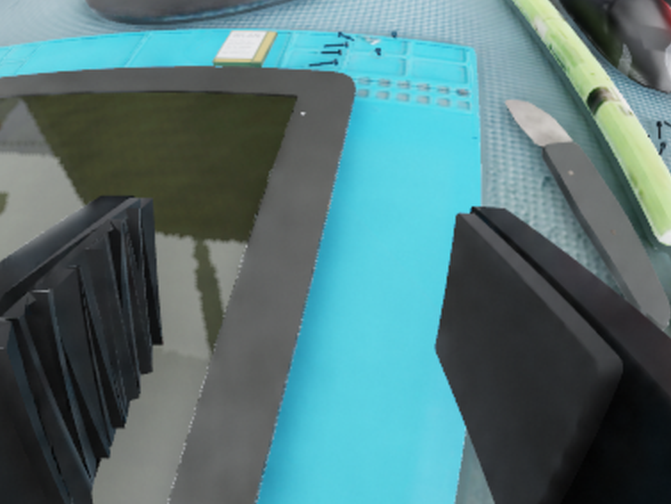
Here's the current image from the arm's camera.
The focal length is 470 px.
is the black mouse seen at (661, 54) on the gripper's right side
Yes.
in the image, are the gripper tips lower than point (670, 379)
No.
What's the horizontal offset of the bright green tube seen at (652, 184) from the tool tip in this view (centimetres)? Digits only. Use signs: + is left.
-13.7
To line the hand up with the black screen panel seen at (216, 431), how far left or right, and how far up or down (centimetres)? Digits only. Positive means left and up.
2.3, -5.7
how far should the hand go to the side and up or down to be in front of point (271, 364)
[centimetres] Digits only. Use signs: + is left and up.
0.9, -4.4
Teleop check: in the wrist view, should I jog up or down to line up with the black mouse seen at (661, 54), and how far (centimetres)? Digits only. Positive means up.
6.7
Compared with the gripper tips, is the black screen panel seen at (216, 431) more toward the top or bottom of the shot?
Bottom.
